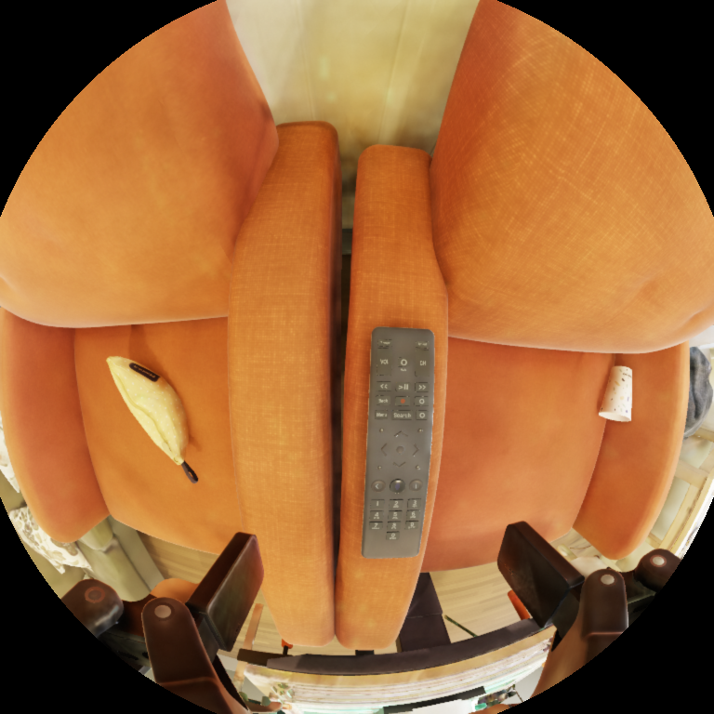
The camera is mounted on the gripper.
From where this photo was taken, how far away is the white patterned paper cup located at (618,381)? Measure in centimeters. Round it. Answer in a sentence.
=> The white patterned paper cup located at (618,381) has a depth from the camera of 37 centimeters.
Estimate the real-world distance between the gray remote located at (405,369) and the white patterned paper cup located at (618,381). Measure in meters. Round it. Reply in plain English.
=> Straight-line distance, the gray remote located at (405,369) to the white patterned paper cup located at (618,381): 0.57 meters.
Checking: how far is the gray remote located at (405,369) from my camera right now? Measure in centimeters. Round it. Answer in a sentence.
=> The camera is separated from the gray remote located at (405,369) by 18 centimeters.
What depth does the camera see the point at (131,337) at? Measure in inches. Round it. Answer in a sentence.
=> The z-distance from the camera to the point at (131,337) is 14 inches.
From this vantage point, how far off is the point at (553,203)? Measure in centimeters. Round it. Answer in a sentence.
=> The distance between the lens and the point at (553,203) is 10 centimeters.
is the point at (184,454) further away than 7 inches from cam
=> yes
